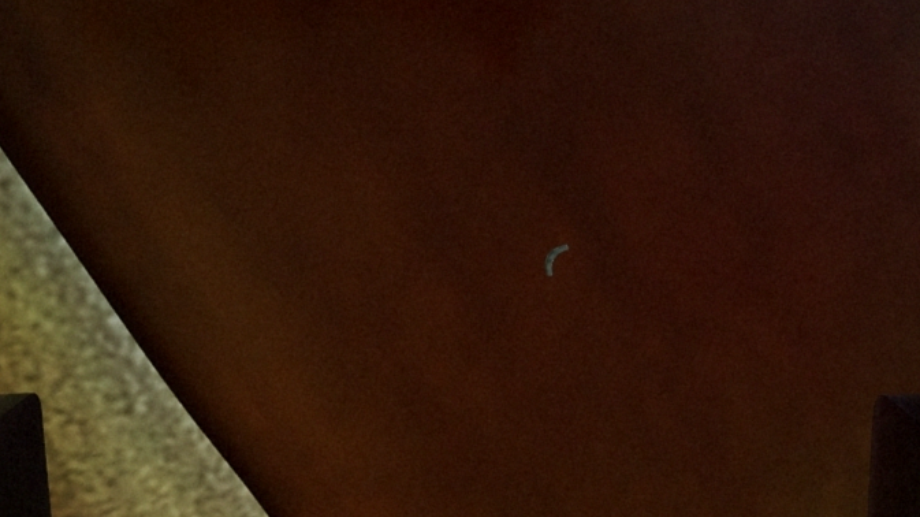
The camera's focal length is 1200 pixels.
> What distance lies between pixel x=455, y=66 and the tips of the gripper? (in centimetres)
11.0
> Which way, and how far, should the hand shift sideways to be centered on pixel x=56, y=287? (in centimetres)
left: 7.5
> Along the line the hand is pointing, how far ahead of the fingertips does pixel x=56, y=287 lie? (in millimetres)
90
